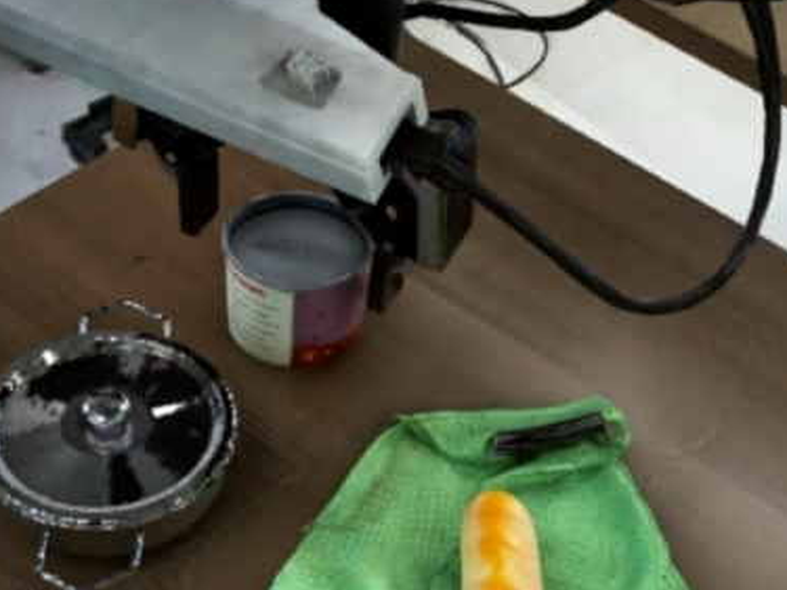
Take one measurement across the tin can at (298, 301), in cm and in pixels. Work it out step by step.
Real span ≈ 8.0 cm
Opposite edges: (298, 191), (298, 367)
Span in pixels = 367 − 191 = 176 px
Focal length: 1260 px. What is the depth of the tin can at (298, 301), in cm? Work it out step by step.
Depth = focal length × real span / span in pixels = 1260 × 8.0 / 176 = 57.3 cm
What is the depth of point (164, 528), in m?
0.496
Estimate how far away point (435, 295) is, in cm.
62.7
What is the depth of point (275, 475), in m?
0.539
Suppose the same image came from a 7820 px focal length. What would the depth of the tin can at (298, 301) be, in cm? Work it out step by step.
Depth = focal length × real span / span in pixels = 7820 × 8.0 / 176 = 355.5 cm
